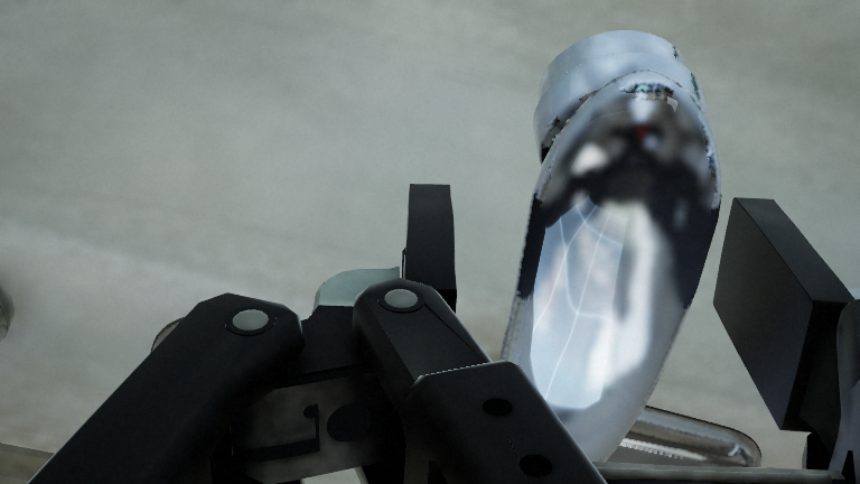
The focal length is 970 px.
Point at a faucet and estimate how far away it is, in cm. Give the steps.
Location: (627, 234)
Edge pixels: (524, 233), (706, 259)
Span in pixels = √((706 − 524)² + (259 − 233)²) = 184 px
Actual span ≈ 2.7 cm
Distance = focal length × actual span / span in pixels = 970 × 2.7 / 184 = 14.2 cm
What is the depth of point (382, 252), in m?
0.374
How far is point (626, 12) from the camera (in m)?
0.490
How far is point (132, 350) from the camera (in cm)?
37.3
